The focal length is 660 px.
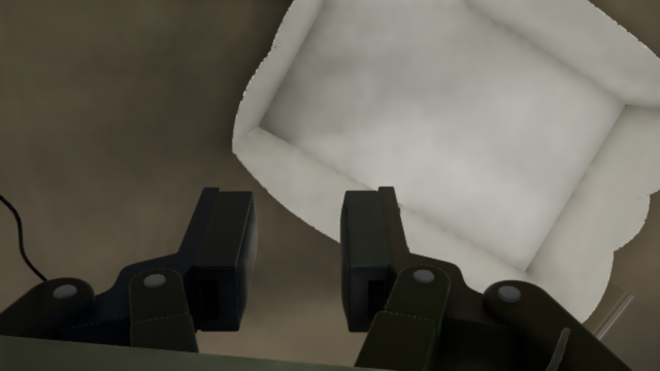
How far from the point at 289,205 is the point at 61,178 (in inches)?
3.84

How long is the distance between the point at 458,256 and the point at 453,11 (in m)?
0.104

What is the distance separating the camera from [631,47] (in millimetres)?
256

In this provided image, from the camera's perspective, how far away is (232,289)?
6.39 inches

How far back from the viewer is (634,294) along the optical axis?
32.1 centimetres

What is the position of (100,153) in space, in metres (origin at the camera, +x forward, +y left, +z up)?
(0.272, 0.094, 0.013)

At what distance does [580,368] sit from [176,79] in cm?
20.0

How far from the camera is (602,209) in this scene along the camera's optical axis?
0.290m

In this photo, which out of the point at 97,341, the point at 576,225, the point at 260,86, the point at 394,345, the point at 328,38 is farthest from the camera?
the point at 576,225

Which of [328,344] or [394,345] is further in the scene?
[328,344]

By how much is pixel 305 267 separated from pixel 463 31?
12.3 centimetres

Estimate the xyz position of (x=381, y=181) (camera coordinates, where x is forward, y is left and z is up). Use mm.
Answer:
(290, -22, 2)

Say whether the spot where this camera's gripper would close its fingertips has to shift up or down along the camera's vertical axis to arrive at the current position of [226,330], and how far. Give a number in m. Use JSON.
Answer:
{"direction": "down", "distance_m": 0.027}

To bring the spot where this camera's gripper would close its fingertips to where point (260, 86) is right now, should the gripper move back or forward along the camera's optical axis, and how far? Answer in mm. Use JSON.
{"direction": "forward", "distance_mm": 44}

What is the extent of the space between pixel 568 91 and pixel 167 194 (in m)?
0.181

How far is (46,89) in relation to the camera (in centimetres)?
26.4

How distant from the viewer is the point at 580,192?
302mm

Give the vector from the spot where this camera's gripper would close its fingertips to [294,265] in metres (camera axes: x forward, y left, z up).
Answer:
(0.087, 0.006, -0.026)

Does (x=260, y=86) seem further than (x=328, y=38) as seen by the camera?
No

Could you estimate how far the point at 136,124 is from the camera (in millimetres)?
271

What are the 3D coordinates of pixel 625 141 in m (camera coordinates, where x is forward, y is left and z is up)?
(0.293, -0.130, 0.019)

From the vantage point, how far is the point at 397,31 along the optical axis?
0.278m

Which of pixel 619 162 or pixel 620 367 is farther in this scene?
pixel 619 162

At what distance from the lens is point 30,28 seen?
0.258 metres

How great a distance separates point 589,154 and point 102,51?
0.708 ft

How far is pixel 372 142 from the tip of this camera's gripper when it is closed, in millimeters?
89

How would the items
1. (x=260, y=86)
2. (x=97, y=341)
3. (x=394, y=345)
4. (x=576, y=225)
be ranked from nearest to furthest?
(x=394, y=345) < (x=97, y=341) < (x=260, y=86) < (x=576, y=225)
